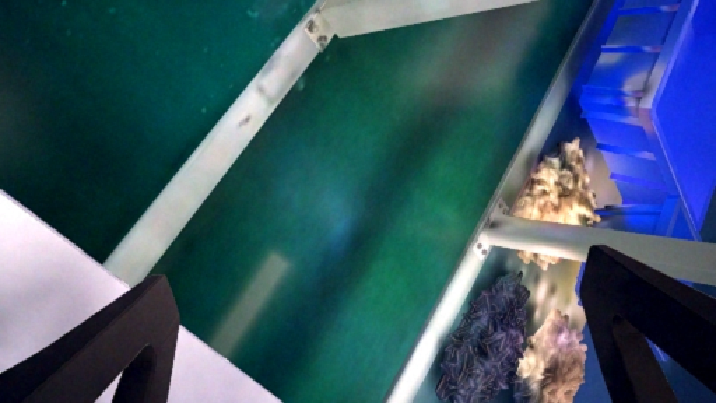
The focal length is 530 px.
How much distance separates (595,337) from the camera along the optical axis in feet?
0.361

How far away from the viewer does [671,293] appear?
3.32 inches

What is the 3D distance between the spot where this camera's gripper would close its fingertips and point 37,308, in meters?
0.112

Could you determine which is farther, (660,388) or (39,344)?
(39,344)

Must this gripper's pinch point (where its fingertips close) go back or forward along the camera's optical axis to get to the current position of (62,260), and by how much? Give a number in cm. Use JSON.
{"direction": "forward", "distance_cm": 5.0}

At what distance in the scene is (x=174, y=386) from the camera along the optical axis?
0.193 meters

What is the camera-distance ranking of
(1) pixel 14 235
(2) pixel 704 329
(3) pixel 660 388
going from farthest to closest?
(1) pixel 14 235
(3) pixel 660 388
(2) pixel 704 329

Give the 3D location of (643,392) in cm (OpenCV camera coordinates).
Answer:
(5.1, 3.4, 9.6)

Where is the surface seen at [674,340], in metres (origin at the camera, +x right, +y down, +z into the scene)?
(0.049, 0.021, 0.082)

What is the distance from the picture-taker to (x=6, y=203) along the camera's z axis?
15.5 centimetres

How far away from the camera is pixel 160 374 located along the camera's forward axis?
0.108 meters

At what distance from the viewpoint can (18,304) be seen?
15.9cm

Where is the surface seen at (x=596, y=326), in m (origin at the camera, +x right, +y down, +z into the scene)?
(0.049, 0.026, 0.109)

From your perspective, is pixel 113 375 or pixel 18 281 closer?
pixel 113 375

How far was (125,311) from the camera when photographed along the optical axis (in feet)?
0.312

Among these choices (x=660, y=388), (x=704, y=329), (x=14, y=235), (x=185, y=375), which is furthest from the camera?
(x=185, y=375)

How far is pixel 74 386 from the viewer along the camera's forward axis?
80mm

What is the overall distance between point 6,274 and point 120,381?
78mm

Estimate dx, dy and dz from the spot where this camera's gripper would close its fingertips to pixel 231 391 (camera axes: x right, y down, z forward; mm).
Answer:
(-53, 56, 93)

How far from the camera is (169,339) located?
0.375 ft

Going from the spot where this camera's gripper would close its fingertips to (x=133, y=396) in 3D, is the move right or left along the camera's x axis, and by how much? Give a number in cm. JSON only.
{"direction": "left", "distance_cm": 4.7}

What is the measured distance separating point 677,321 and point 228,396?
17.1 cm

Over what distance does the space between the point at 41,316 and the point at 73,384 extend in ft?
0.330

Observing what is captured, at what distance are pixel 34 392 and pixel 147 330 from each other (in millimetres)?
32

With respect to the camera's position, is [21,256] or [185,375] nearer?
[21,256]

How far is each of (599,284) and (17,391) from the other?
10.1 cm
